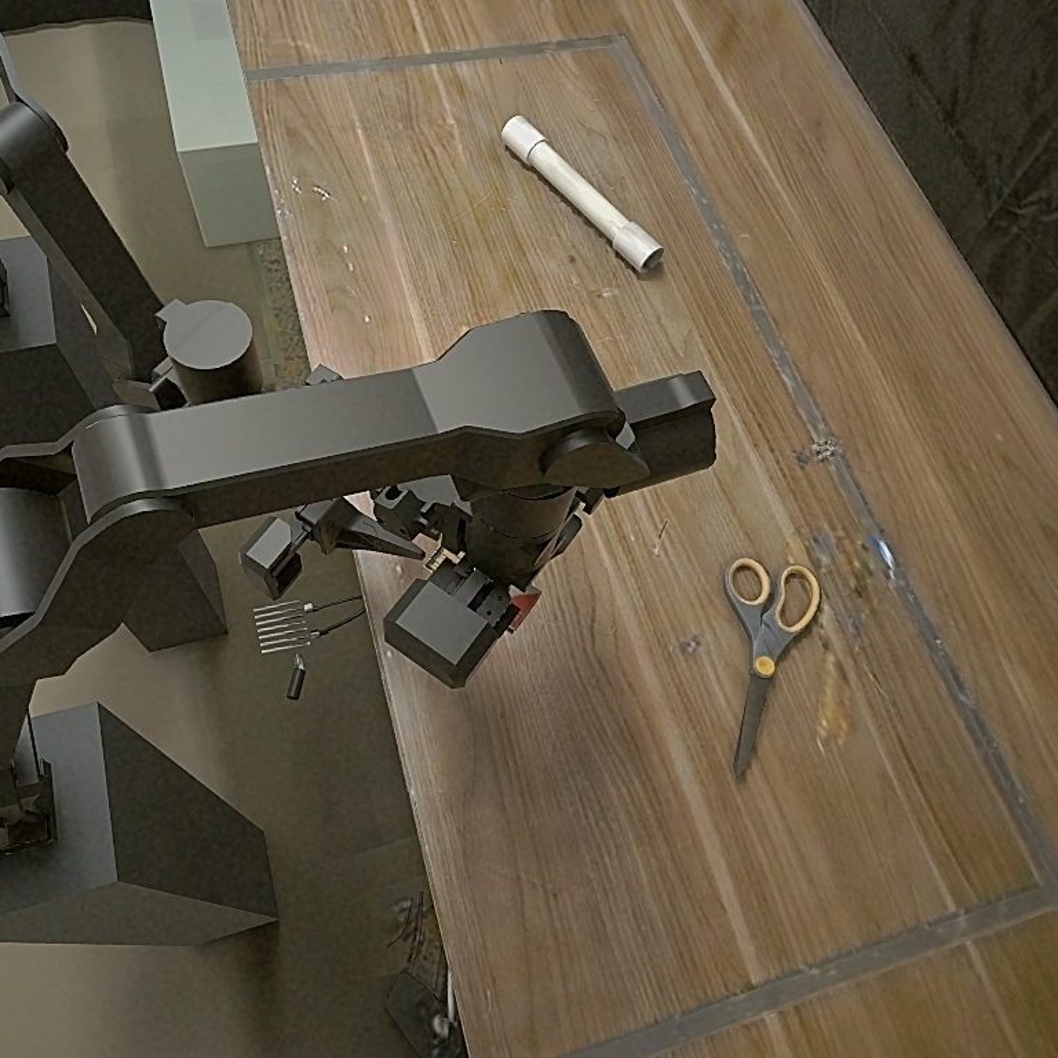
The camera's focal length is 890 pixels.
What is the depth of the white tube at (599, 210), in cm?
101.7
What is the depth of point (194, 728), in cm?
155.8
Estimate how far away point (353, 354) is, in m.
0.876
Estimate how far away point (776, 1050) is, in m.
0.650
